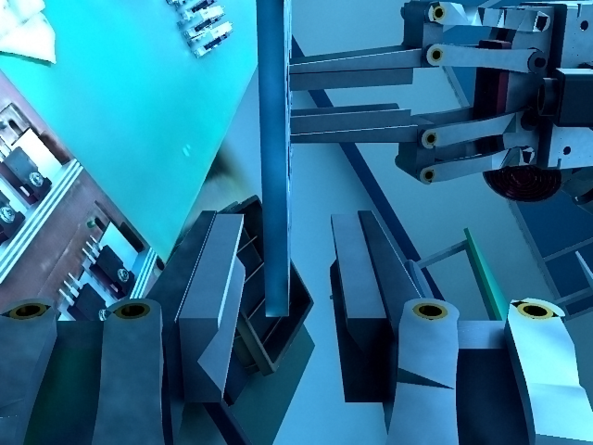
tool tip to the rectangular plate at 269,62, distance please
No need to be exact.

6 centimetres.

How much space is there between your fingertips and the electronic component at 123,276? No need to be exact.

13 centimetres.

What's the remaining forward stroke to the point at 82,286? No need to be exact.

7 centimetres.

